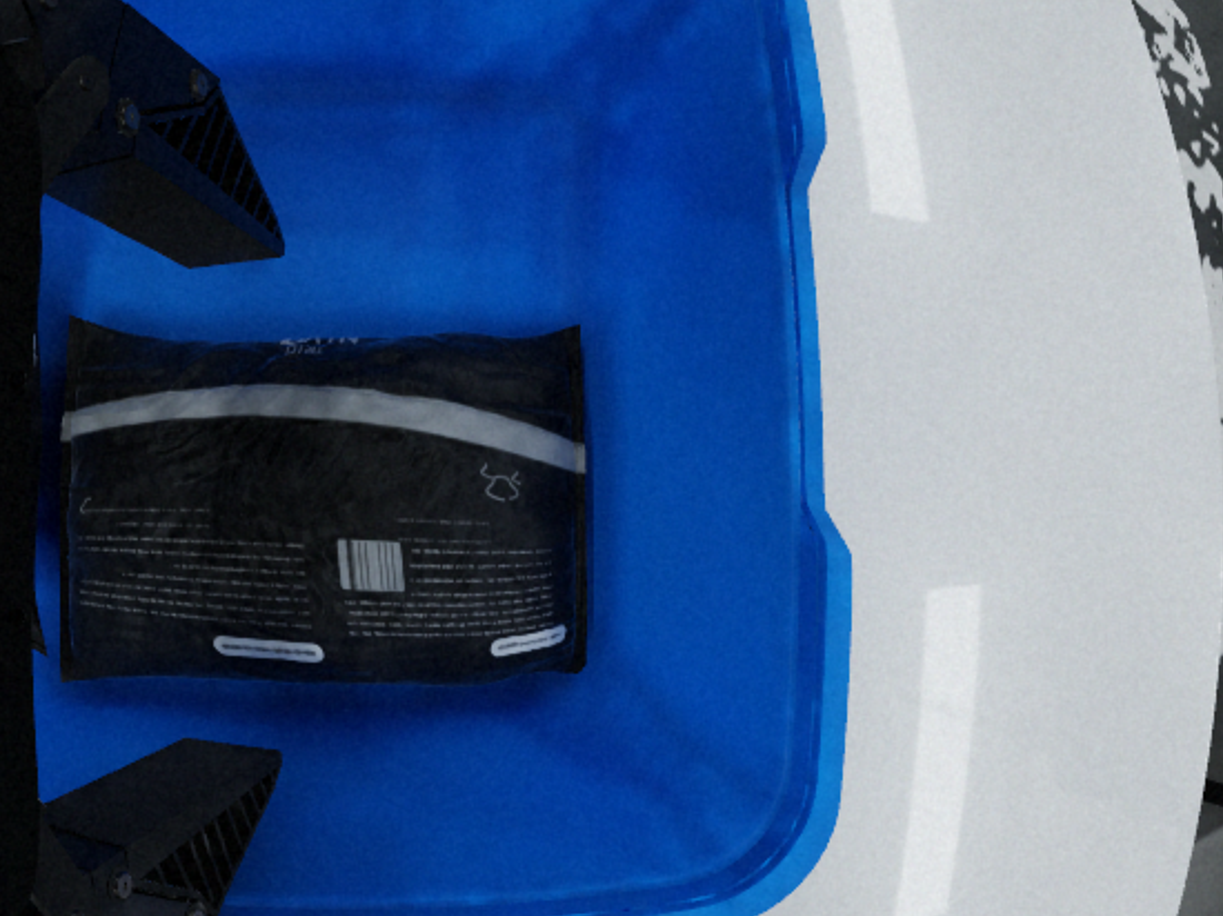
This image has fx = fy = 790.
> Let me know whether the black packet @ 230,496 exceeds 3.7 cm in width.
Yes
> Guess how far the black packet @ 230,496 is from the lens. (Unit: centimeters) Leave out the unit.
15.8
